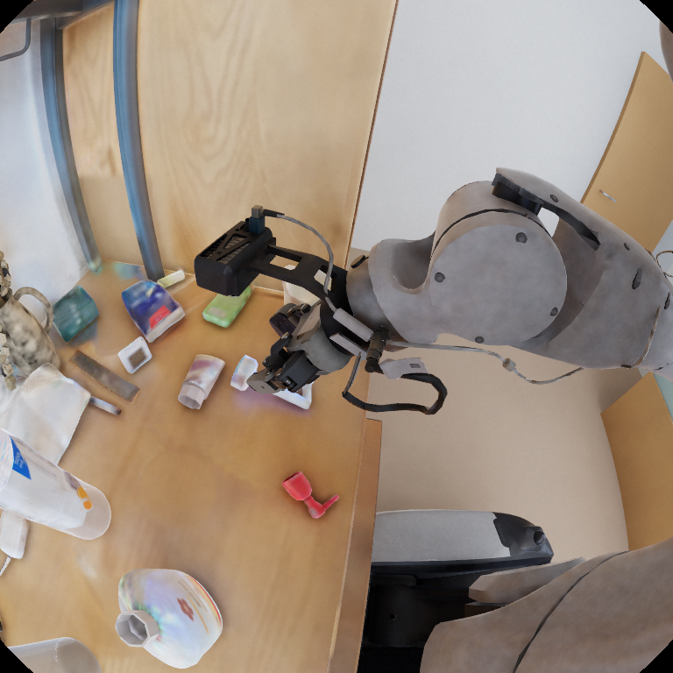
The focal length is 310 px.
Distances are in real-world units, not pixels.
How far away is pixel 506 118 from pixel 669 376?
5.734 ft

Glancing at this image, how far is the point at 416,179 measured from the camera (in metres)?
1.630

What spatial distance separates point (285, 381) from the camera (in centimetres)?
25.0

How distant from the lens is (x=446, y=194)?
65.48 inches

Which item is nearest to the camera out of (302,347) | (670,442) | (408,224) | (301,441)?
(302,347)

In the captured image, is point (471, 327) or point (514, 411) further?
point (514, 411)

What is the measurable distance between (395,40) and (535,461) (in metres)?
2.174

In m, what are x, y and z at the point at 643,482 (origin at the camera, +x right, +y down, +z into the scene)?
(1.603, 0.762, 0.928)

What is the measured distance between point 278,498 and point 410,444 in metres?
0.973

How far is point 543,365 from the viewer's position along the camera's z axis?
63.20 inches

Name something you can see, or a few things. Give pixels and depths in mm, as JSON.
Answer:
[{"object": "grey-brown rectangular strip", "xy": [93, 367], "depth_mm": 349}, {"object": "white lotion bottle", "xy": [163, 627], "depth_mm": 105}, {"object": "clear bottle", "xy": [62, 507], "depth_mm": 162}]

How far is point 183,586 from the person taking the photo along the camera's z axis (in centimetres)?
16.7

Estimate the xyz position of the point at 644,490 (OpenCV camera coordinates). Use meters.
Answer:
(1.596, 0.797, 0.902)

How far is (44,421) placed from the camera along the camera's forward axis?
0.241 metres

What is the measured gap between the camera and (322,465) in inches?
13.15

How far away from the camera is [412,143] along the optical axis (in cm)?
147.4

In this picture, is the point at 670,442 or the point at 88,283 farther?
the point at 670,442

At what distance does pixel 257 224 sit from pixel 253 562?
1.028ft
